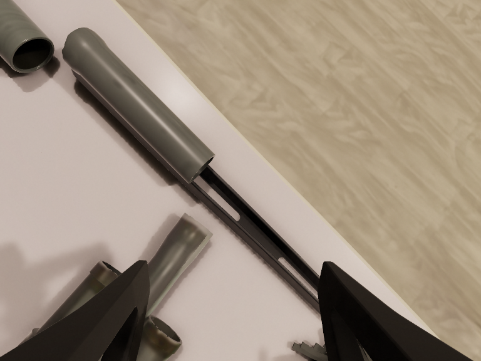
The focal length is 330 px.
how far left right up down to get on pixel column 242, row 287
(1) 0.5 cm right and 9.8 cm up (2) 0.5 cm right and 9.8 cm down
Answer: 2
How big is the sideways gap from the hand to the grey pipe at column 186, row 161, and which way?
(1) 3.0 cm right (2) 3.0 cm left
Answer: 2
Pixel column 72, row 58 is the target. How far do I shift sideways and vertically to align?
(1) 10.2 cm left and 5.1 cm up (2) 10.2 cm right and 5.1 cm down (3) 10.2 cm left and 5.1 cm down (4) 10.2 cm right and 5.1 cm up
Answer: 1
